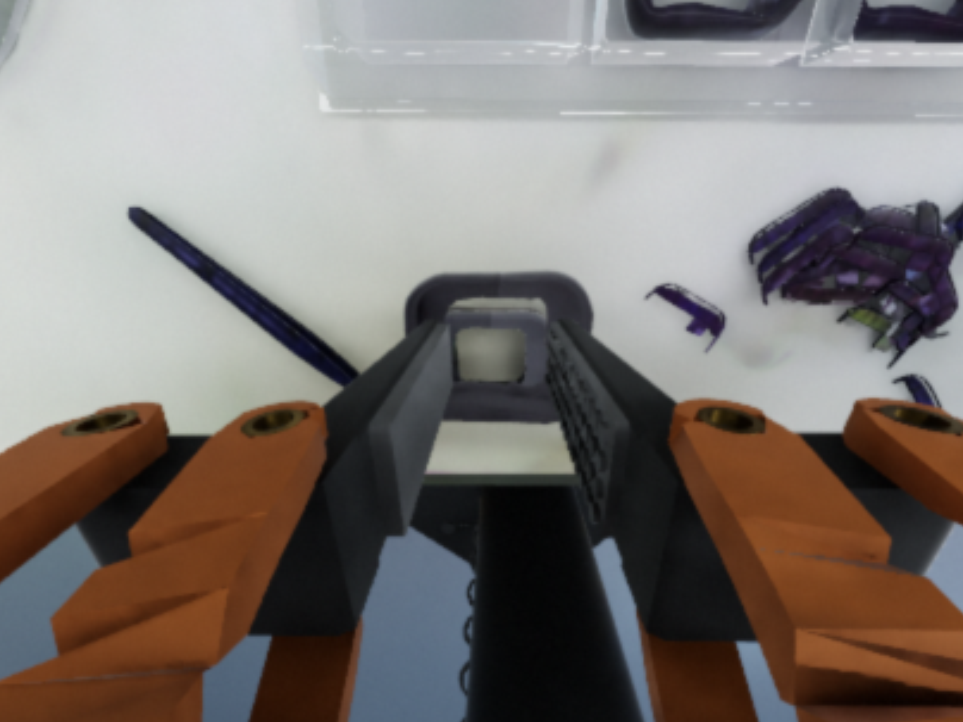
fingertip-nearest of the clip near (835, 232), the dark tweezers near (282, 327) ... the dark tweezers
